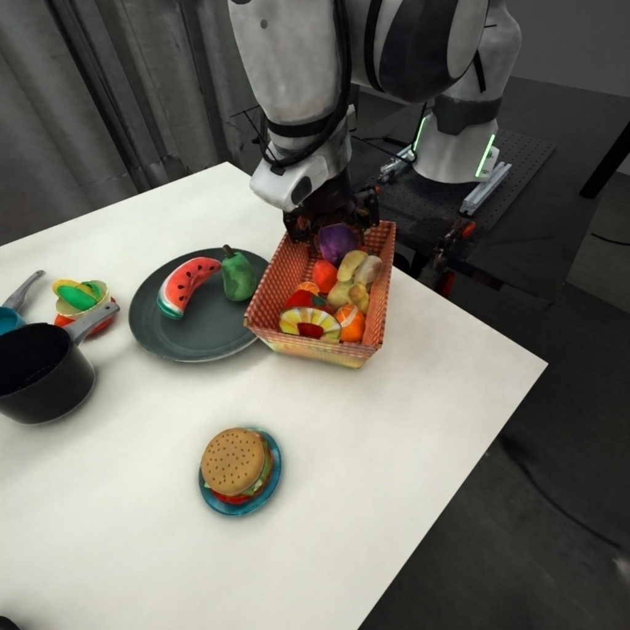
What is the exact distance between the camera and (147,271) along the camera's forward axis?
1.977 ft

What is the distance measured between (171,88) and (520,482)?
181.7 centimetres

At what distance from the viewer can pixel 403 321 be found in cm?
51.5

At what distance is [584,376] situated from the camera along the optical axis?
1.274 m

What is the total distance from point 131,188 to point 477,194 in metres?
1.192

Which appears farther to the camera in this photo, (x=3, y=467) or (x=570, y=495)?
(x=570, y=495)

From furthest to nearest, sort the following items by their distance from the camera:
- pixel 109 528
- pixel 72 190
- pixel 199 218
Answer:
pixel 72 190 > pixel 199 218 > pixel 109 528

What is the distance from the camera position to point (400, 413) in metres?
0.416

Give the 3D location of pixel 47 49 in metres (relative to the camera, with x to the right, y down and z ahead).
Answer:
(-0.731, -0.726, 0.831)

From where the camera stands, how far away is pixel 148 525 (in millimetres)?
341

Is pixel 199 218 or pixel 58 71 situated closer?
pixel 199 218

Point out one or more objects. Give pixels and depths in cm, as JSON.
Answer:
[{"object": "black pot", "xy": [34, 387], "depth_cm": 35.8}, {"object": "toy hamburger", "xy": [235, 461], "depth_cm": 32.1}, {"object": "melon", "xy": [192, 277], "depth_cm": 50.0}]

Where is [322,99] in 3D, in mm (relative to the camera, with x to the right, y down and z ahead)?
(7, -201, 285)

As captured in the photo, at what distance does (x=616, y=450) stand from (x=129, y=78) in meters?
2.168

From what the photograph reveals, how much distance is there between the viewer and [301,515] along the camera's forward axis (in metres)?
0.345

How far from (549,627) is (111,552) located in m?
1.145

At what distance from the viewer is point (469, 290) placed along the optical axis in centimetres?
159.0

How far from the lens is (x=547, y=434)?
1.131 metres
